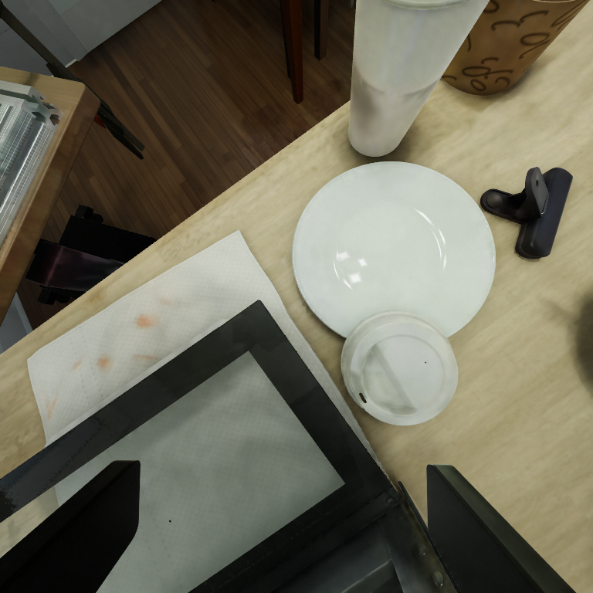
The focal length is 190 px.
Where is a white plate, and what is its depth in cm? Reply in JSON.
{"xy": [425, 229], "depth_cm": 18.7}
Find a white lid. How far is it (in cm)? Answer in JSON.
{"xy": [396, 382], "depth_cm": 14.9}
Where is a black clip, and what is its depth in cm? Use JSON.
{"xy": [541, 215], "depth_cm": 16.8}
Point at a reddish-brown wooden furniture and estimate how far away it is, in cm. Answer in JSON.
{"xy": [296, 82], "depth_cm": 115.4}
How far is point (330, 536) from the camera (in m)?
0.141
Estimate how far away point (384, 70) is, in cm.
13.3
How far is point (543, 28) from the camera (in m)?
0.154
